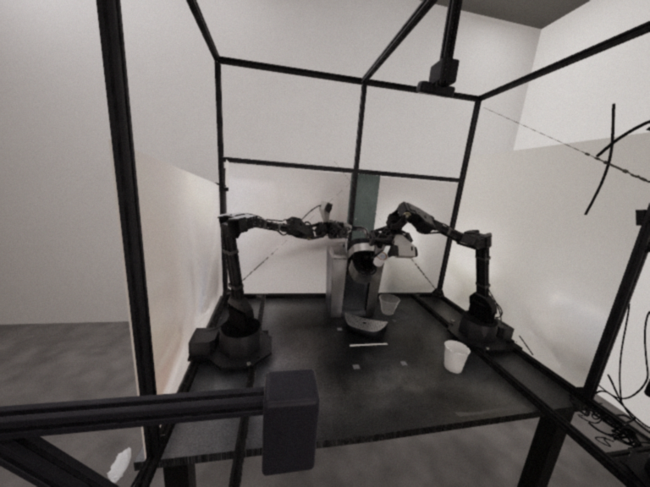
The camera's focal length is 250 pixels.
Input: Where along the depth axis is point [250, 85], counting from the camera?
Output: 1.96 meters.
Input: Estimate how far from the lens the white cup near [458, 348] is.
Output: 0.86 meters.
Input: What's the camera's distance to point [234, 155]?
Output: 2.05 meters.
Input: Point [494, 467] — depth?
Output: 1.25 meters.
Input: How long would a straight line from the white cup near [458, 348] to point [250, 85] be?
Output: 2.21 meters.
